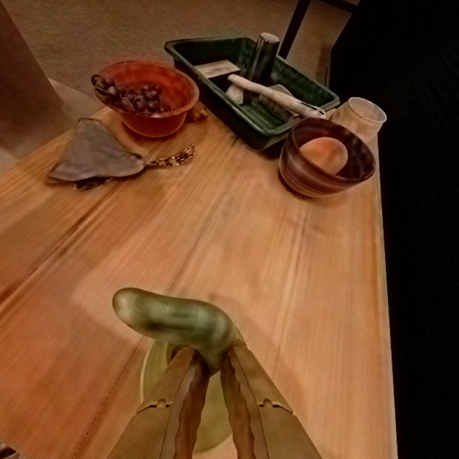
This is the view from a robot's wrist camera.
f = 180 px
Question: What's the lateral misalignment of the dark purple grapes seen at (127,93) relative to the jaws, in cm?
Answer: 11.5 left

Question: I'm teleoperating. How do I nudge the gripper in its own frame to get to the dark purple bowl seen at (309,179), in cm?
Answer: 14.4 right, 10.6 up, 18.2 forward

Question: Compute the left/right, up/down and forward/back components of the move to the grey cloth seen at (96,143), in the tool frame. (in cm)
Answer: 19.4 left, 16.4 up, 21.1 forward

